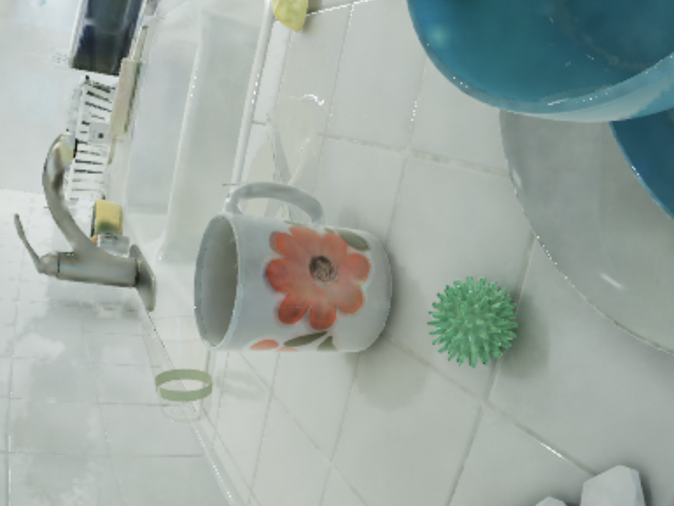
- Need depth of pixel column 272, row 295 from the camera. Roughly is fine. Write numbers in words.
- thirty centimetres
- Need depth of pixel column 123, row 251 from the camera. Roughly is fine. Write numbers in words.
- one hundred thirteen centimetres
- Need depth of the green ball located at column 464, row 333 from the camera. Roughly is fine. Write numbers in words.
- twenty-four centimetres
- Need depth of the white flower mug located at column 328, row 279 from the camera. Roughly is fine. Write numbers in words.
- thirty-two centimetres
- Need depth of pixel column 34, row 74 from the camera. Roughly is fine. Write numbers in words.
- one hundred sixty-one centimetres
- Need depth of pixel column 233, row 358 from the camera. Roughly is fine. Write numbers in words.
- fifty-six centimetres
